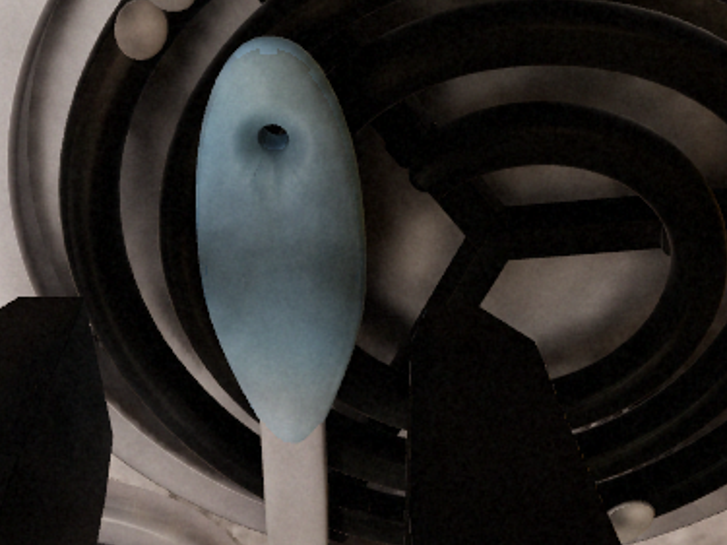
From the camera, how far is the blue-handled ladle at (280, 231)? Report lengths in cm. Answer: 12.1 cm
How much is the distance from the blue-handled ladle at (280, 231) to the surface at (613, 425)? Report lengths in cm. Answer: 6.0 cm
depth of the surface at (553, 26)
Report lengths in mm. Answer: 113 mm
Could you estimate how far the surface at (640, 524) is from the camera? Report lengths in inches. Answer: 6.2 in
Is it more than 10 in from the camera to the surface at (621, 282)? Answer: nope
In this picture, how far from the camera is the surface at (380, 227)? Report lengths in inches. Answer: 5.7 in
